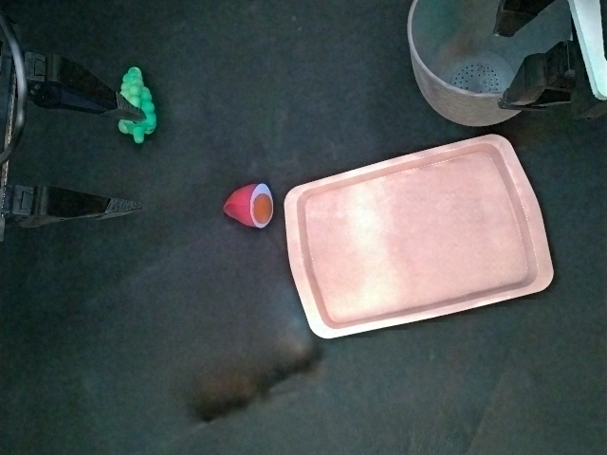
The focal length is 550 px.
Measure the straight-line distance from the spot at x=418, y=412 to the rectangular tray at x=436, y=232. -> ~0.159 m.
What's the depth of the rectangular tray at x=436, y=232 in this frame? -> ~0.504 m.
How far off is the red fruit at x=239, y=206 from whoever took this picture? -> ~0.517 m.
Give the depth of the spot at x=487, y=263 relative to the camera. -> ~0.489 m.
